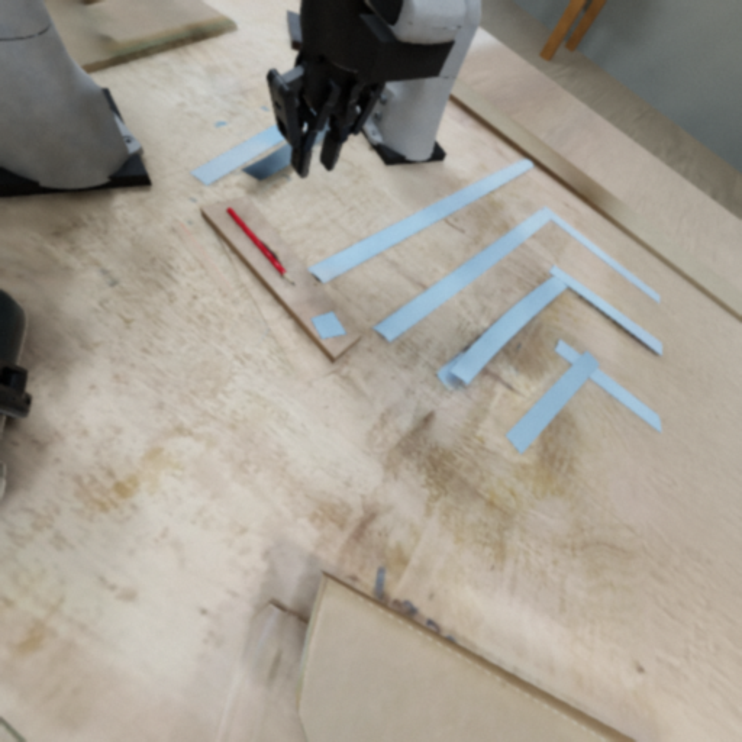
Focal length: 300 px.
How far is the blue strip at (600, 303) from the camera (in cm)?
64.2
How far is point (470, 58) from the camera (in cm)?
104.1
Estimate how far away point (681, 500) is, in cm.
49.7
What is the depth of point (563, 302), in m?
0.62
